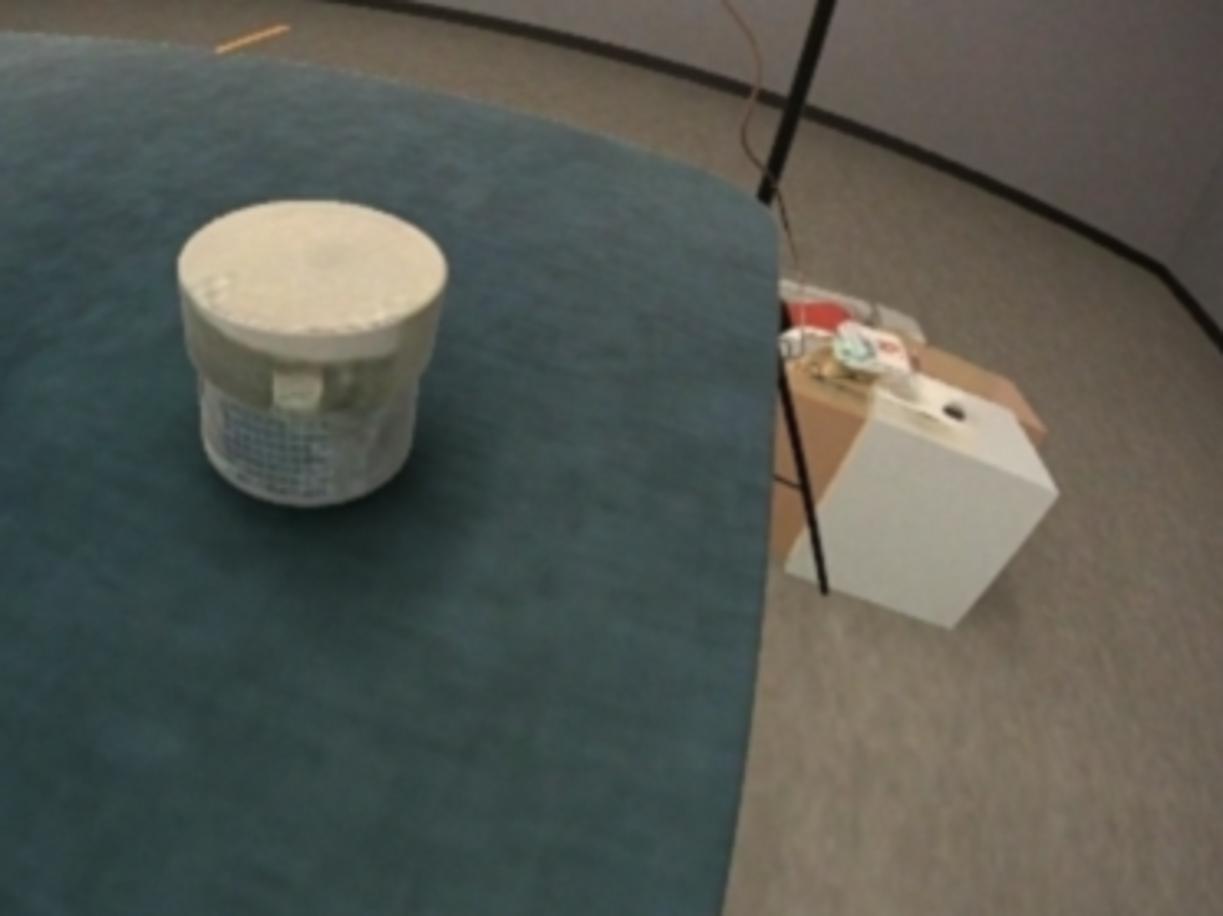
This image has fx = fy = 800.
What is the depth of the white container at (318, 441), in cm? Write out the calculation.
Real size ~ 4.5 cm
Endpoints: (204, 438), (411, 444)
Size in pixels = sqrt((411 - 204)**2 + (444 - 438)**2) = 207 px
Depth = focal length * real size / size in pixels = 800 * 4.5 / 207 = 17.4 cm
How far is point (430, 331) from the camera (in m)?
0.155
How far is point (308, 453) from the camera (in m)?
0.156
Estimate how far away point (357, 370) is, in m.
0.144
